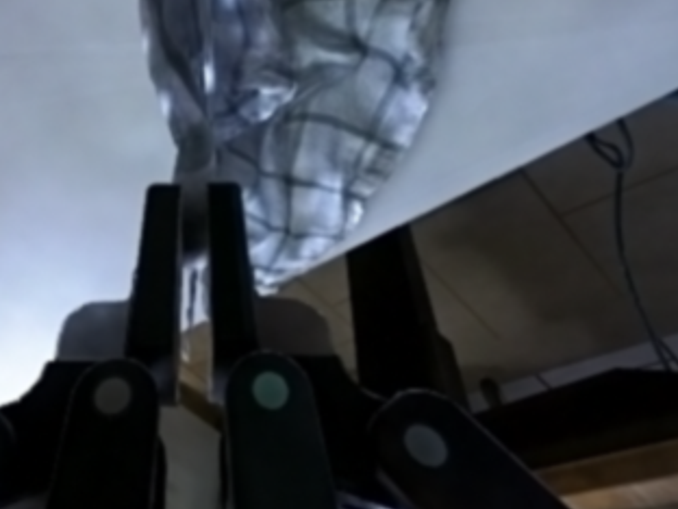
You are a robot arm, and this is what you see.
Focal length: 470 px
The actual distance between the point at (83,257) and the point at (222,338) is close to 28 cm.
Along the camera's viewing axis, the point at (420,207) is 28 cm out.
The distance from the camera to the point at (561,205) comes out to 129 cm.
